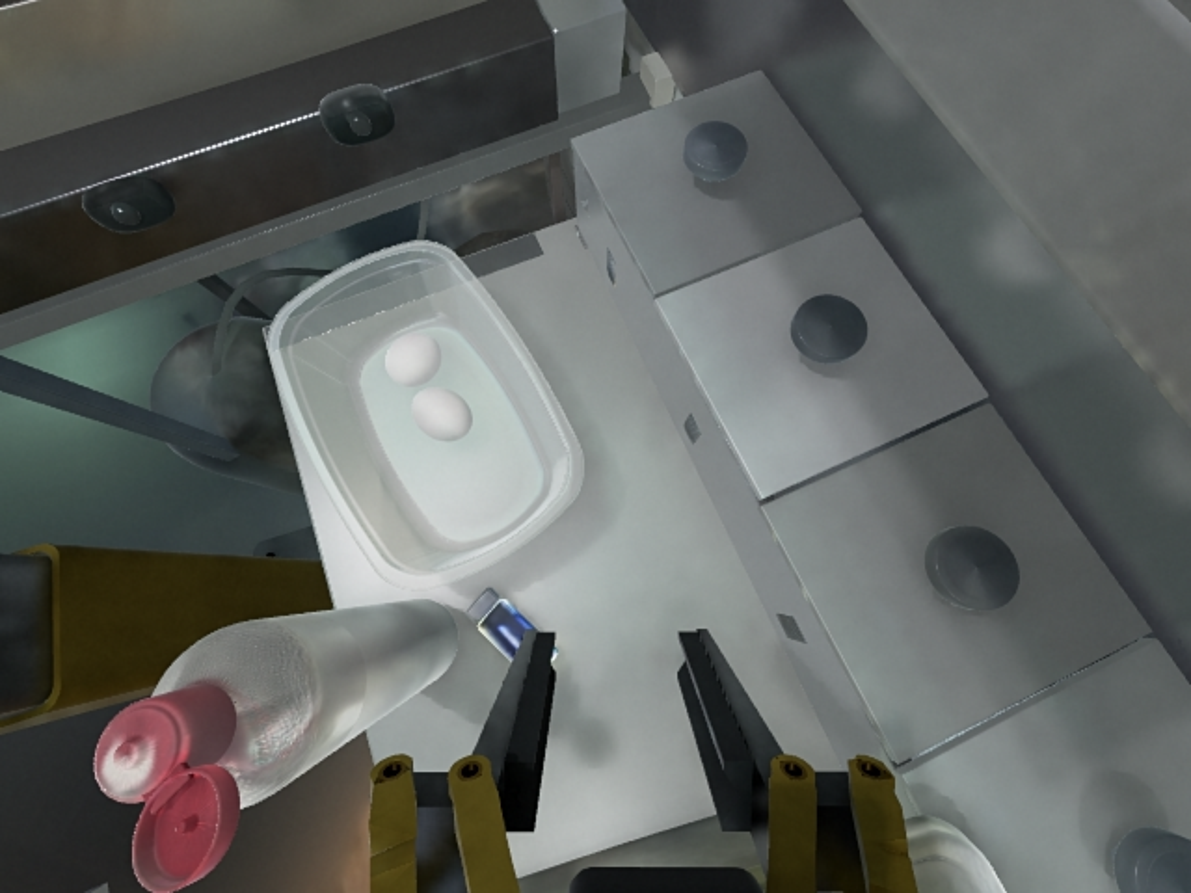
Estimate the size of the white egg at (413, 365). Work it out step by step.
Actual span ≈ 4.4 cm
Edges: (413, 333), (413, 386)
Apparent span = 386 − 333 = 53 px
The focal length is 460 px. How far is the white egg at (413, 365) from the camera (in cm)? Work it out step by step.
Distance = focal length × actual span ÷ apparent span = 460 × 4.4 ÷ 53 = 38.2 cm
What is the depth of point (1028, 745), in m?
0.25
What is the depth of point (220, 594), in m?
0.64
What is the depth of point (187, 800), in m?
0.13
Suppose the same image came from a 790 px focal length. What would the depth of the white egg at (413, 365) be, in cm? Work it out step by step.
Distance = focal length × actual span ÷ apparent span = 790 × 4.4 ÷ 53 = 65.6 cm
